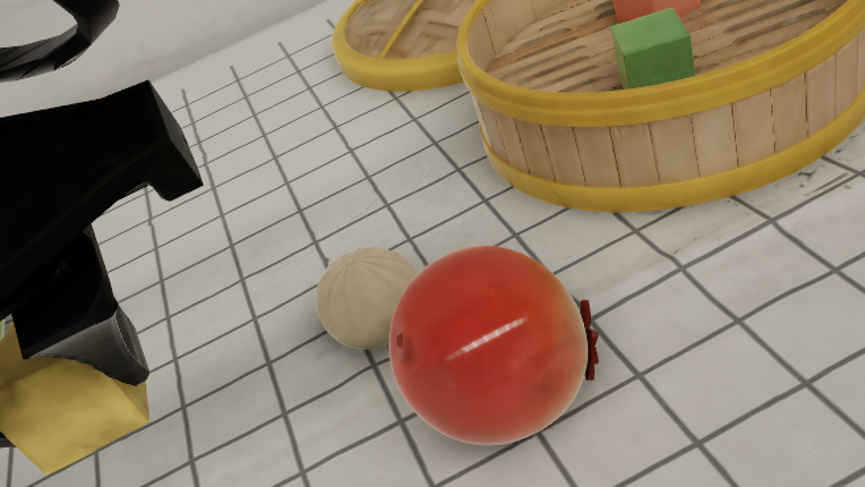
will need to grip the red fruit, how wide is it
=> Probably around 7.6 centimetres.
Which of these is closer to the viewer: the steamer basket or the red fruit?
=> The red fruit.
